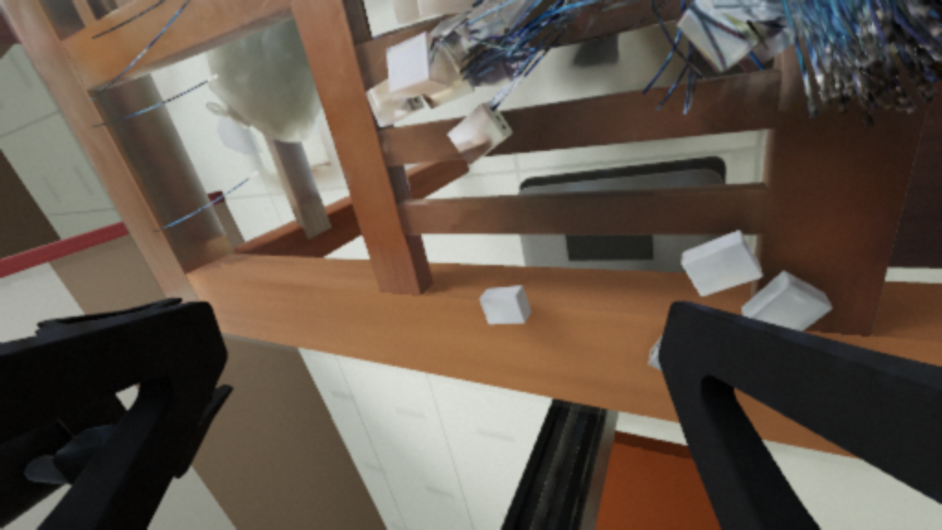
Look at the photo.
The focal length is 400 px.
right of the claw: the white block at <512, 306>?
yep

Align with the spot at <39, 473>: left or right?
To bring the tool in line with the spot at <39, 473>, nudge it left.

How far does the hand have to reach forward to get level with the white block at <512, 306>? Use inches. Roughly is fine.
The along-axis distance from the fingertips to the white block at <512, 306> works out to 8 in.

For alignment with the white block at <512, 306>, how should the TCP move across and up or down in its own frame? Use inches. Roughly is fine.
In gripper coordinates, pointing the fingers straight at the white block at <512, 306> calls for a shift of 1 in right and 5 in down.

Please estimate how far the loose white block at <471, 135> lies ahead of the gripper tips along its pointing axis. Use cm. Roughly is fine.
To be level with the loose white block at <471, 135>, the gripper must still advance 20 cm.

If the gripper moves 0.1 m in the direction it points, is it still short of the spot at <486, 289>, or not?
yep

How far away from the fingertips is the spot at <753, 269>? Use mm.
Right now, the spot at <753, 269> is 212 mm from the gripper tips.

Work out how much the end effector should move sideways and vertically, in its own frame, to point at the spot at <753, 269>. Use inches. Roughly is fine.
The alignment correction needed for the spot at <753, 269> in the end effector's frame is 6 in right and 2 in down.

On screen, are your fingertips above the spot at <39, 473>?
Yep.

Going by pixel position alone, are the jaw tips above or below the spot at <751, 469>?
The jaw tips appear above the spot at <751, 469> in the picture.

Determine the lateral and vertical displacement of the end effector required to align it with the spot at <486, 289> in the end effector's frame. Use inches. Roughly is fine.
The in-plane displacement from the gripper axis to the spot at <486, 289> amounts to 1 in right and 5 in down.

